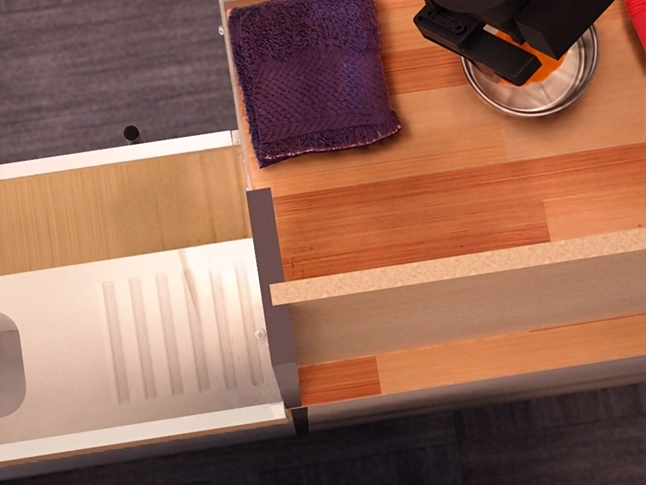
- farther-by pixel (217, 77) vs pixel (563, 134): 0.55 metres
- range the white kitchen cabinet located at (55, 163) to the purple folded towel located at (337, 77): 0.25 metres
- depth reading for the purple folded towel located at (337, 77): 1.28 metres
